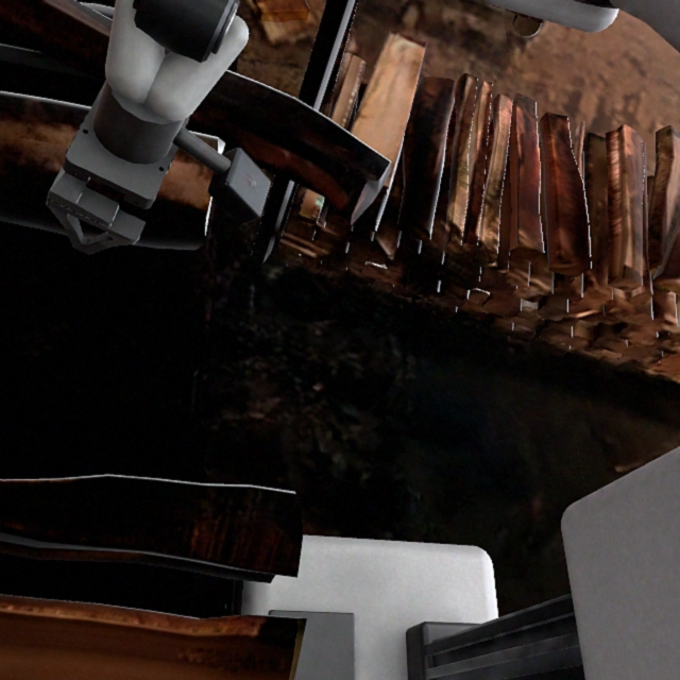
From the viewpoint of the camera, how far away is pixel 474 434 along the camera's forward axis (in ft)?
5.597

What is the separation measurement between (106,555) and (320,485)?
0.983 meters

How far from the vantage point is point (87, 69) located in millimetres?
767

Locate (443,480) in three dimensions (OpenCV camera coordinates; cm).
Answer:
(23.9, 32.5, 164.1)

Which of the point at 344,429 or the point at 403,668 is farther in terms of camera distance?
the point at 344,429

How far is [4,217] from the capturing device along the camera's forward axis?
68.2 centimetres

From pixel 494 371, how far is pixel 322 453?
52.6 centimetres

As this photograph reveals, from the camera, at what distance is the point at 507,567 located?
1563 millimetres

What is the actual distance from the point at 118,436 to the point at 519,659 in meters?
0.574

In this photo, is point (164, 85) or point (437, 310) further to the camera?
point (437, 310)

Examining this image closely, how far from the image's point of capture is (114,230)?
51.4 centimetres

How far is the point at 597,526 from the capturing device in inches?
21.93

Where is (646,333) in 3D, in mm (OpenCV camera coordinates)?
(672, -15, 1559)

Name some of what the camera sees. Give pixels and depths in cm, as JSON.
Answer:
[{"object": "flat slab", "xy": [176, 539], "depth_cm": 56.4}, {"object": "plank", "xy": [619, 277], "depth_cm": 144.6}]

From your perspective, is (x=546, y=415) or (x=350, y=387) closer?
(x=350, y=387)

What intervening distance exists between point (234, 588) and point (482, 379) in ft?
2.683

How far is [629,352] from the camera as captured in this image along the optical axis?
5.313 feet

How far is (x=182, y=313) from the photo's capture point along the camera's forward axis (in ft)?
2.305
